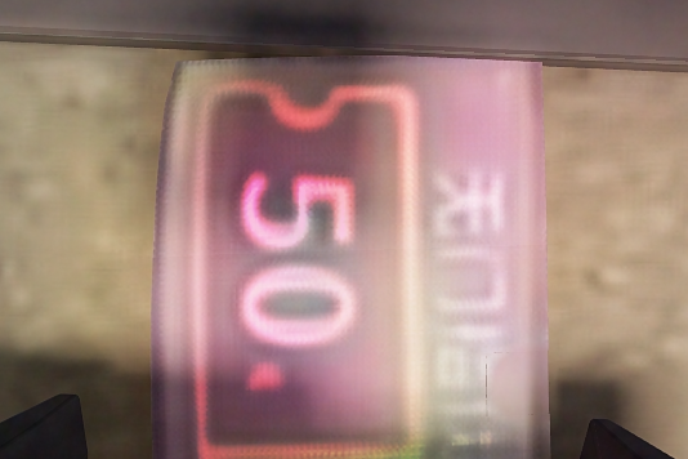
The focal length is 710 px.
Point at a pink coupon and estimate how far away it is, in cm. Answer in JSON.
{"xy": [340, 223], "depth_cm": 13.0}
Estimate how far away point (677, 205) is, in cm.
13.5
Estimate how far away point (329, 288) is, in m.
0.13
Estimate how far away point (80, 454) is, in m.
0.11
